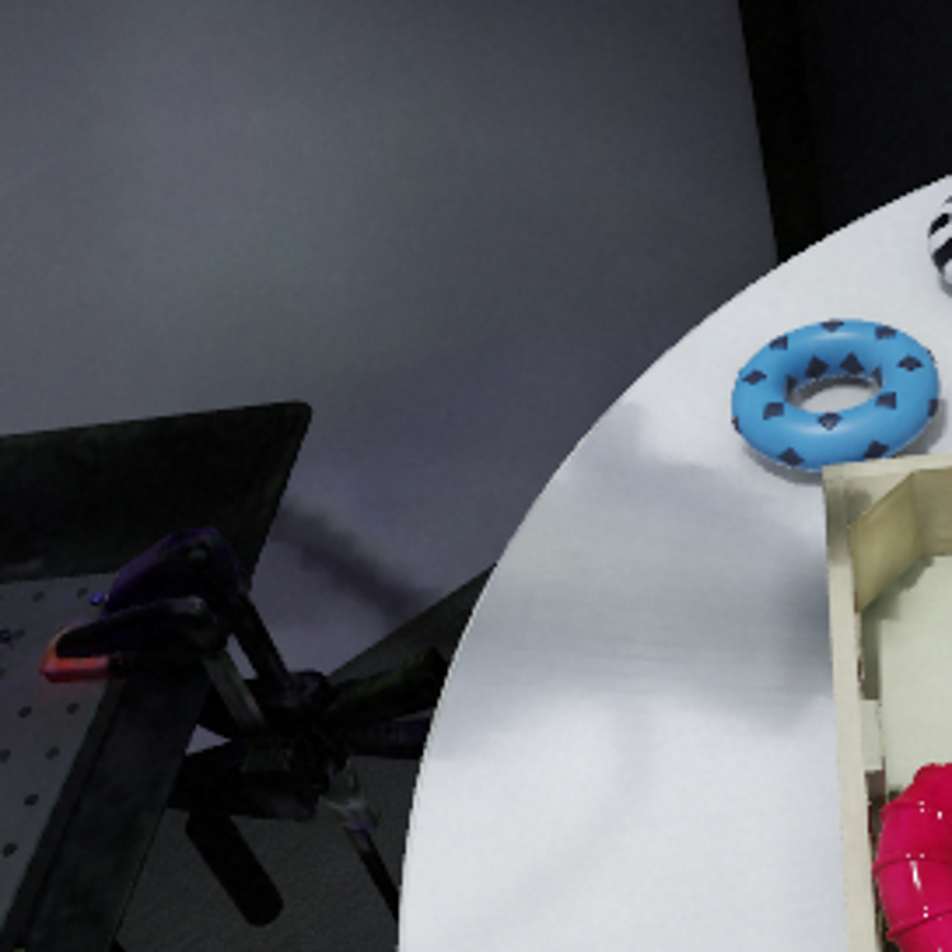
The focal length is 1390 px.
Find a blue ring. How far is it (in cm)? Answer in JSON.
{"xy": [915, 383], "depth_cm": 63.0}
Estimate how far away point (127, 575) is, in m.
0.64
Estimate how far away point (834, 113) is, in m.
2.10
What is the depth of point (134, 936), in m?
1.90
